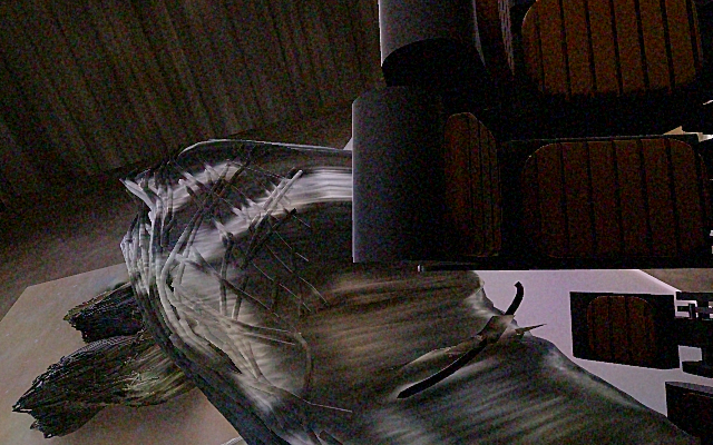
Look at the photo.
<question>Which object, the spot at (291, 214) or the spot at (546, 59), has more distance to the camera? Answer in a sentence.</question>
<answer>The spot at (291, 214) lies farther out.</answer>
<question>Is the spot at (166, 329) more in the foreground than the spot at (293, 219)? (yes/no)</question>
<answer>yes</answer>
<question>Work out how far the spot at (491, 327) is from the camera's viewpoint. I need it in cm. Tell me briefly.</question>
<answer>Maybe 10.3 centimeters.</answer>
<question>In three-dimensional space, how far apart are the spot at (546, 59) and the spot at (291, 214), in cm? Answer in a sentence.</question>
<answer>It's about 7.8 centimeters.</answer>
<question>What is the depth value of the spot at (398, 342), in cm? Answer in a sentence.</question>
<answer>The depth is 10.9 centimeters.</answer>
<question>Estimate how far from the lens the spot at (602, 335) is. I need it in cm. Answer in a sentence.</question>
<answer>The depth is 11.5 centimeters.</answer>
